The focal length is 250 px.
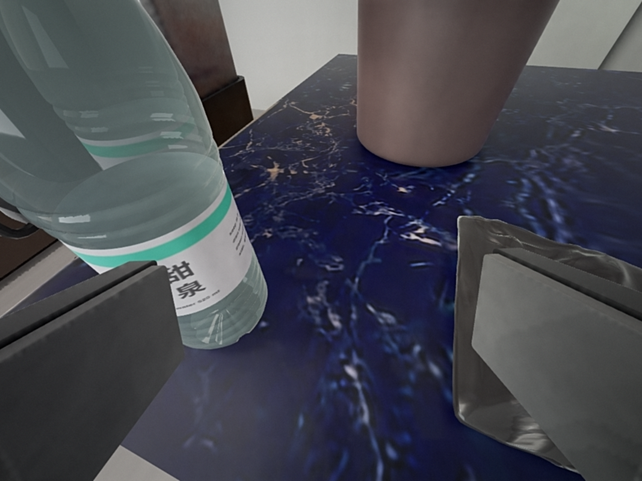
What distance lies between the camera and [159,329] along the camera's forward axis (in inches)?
2.34

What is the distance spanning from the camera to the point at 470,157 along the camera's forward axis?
29.2 cm

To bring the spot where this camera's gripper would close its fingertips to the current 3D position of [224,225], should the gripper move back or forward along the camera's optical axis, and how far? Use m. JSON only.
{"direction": "forward", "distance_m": 0.042}

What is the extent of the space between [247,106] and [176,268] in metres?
0.487

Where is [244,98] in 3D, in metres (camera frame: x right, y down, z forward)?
(-0.143, -0.268, 0.481)

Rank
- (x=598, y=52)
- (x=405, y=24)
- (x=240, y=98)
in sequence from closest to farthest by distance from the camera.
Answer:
(x=405, y=24), (x=240, y=98), (x=598, y=52)

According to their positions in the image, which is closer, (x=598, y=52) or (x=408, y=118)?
(x=408, y=118)

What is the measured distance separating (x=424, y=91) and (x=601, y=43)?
1.391m

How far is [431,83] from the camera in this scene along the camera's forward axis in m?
0.225

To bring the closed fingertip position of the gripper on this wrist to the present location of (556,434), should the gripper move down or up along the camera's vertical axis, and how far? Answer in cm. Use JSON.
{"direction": "down", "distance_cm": 1.6}

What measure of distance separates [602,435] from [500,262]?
3.1 centimetres

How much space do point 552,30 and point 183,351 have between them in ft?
5.199

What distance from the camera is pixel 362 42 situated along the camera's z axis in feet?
0.829

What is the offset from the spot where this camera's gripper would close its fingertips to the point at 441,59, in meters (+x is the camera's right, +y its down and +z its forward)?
(0.100, -0.169, 0.144)

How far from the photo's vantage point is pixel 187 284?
10.7cm

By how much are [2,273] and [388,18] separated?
171.9 cm

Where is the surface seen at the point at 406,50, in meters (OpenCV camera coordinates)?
(0.074, -0.164, 0.217)

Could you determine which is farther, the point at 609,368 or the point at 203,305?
the point at 203,305

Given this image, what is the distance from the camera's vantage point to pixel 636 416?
31mm

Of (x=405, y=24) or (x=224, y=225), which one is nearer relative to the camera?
(x=224, y=225)

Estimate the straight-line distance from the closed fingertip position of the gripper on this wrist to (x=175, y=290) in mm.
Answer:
73

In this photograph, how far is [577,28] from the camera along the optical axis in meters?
0.960

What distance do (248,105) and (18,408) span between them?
553mm

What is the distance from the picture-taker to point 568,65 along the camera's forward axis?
103.8 cm

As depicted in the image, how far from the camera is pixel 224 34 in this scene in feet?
1.360

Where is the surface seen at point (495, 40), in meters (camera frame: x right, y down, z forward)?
(0.138, -0.158, 0.197)

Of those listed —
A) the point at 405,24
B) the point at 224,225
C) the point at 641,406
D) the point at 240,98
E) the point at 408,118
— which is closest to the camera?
the point at 641,406
